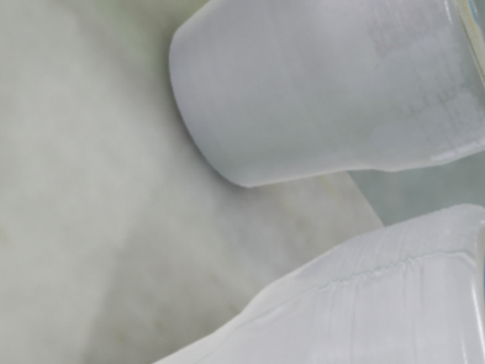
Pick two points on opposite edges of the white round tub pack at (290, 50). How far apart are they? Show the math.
True size ≈ 15.1 cm
Edge pixels: (169, 67), (481, 24)
Size in pixels = √((481 − 169)² + (67 − 24)²) = 315 px
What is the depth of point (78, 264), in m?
0.225
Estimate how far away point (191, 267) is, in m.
0.288
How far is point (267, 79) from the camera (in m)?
0.282
